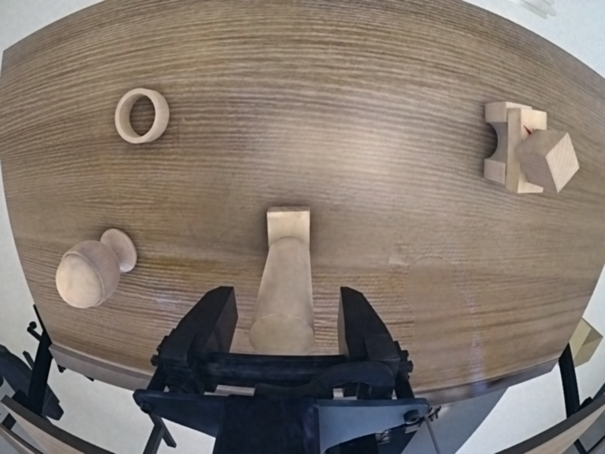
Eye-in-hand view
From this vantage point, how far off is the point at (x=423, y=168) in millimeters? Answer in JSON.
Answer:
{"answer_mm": 196}
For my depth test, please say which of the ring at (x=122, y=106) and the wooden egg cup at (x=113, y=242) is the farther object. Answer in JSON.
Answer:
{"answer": "wooden egg cup"}
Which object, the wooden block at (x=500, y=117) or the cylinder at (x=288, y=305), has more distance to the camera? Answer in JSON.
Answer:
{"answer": "wooden block"}
